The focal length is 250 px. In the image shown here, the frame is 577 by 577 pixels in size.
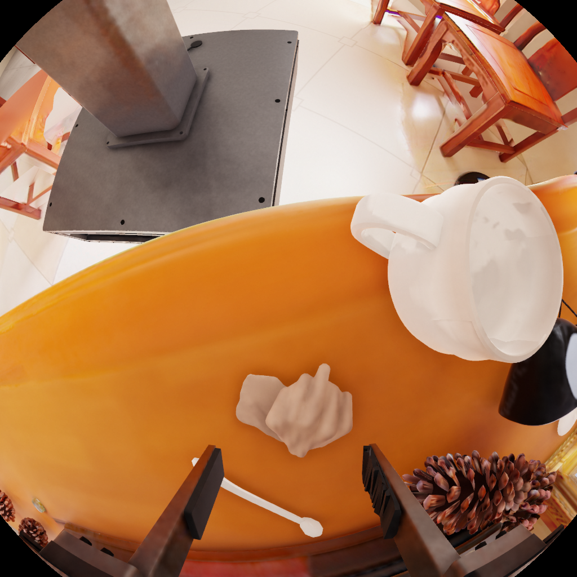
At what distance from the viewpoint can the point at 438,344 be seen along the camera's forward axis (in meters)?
0.103

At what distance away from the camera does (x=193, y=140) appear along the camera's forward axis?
1.182 feet

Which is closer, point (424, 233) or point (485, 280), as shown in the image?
point (424, 233)

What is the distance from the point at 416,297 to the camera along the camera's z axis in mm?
98

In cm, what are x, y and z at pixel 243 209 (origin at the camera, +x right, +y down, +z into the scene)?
(-6.8, -11.8, 36.2)

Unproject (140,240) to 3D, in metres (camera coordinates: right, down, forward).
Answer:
(-0.331, -0.108, 0.492)

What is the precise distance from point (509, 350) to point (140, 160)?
0.527 metres

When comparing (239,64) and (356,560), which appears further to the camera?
(239,64)

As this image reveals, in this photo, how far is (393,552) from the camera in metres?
0.111

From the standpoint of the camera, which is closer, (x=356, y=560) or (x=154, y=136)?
(x=356, y=560)

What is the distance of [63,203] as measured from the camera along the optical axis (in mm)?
356

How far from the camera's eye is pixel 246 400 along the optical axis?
140 mm

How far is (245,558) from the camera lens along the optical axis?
0.136 metres

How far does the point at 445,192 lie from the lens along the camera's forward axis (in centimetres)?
9.3

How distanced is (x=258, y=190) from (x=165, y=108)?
21.2 centimetres

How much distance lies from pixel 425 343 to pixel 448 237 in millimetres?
60
